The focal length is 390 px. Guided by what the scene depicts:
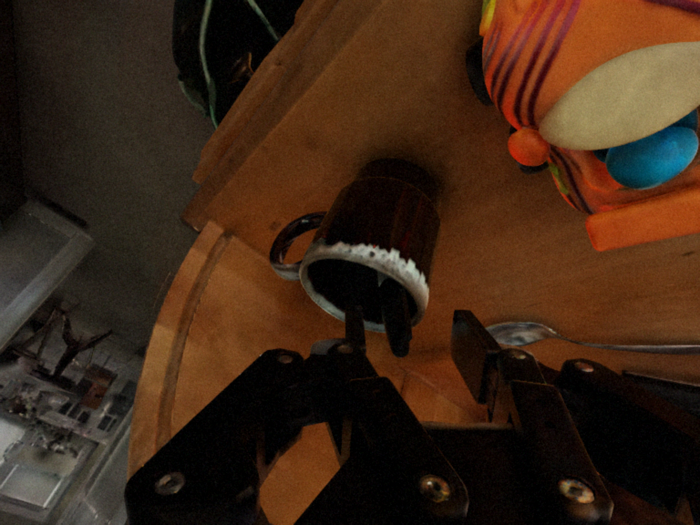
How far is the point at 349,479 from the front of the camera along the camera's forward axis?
78 millimetres

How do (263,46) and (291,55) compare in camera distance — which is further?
(263,46)

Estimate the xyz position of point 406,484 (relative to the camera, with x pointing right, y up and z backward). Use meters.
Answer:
(0.010, -0.039, -0.069)

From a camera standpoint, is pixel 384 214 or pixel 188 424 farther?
pixel 384 214

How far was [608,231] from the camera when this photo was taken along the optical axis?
0.16 metres

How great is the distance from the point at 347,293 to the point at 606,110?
170 millimetres

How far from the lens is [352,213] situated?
0.21m

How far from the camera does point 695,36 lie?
0.337 ft

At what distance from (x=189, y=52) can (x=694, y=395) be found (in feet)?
2.54

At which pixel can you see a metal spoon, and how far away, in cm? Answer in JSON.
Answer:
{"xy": [507, 331], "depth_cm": 34.8}

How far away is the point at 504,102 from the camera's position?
140 mm

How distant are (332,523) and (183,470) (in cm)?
3.0

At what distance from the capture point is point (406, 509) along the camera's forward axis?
0.07m

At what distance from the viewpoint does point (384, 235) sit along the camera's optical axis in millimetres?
196

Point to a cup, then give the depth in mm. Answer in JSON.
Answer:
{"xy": [371, 238], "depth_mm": 194}

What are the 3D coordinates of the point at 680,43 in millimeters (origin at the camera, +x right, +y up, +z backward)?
(89, 59, -105)

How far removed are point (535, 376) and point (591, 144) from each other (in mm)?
76

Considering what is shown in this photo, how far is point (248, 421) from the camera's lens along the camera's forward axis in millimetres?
91

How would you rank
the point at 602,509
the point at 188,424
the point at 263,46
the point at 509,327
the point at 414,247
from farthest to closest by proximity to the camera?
the point at 263,46
the point at 509,327
the point at 414,247
the point at 188,424
the point at 602,509
